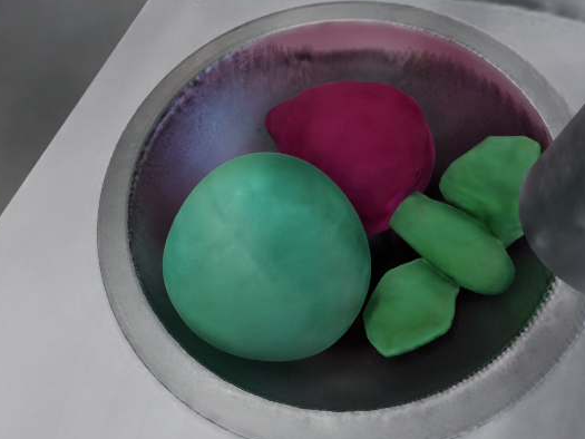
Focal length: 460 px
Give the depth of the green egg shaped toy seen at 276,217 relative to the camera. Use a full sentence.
The green egg shaped toy seen at 276,217 lies at roughly 4.7 inches from the camera.

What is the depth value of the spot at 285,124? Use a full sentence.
The camera sees the spot at 285,124 at a depth of 6.9 inches.

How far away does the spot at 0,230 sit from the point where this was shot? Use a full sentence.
The spot at 0,230 appears at a camera distance of 6.4 inches.

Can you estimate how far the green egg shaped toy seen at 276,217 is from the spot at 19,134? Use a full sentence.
The actual distance between the spot at 19,134 and the green egg shaped toy seen at 276,217 is close to 31.9 inches.

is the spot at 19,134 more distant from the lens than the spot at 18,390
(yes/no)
yes

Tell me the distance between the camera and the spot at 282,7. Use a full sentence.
The camera sees the spot at 282,7 at a depth of 7.5 inches.

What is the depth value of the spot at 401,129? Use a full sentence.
The z-distance from the camera to the spot at 401,129 is 6.2 inches.

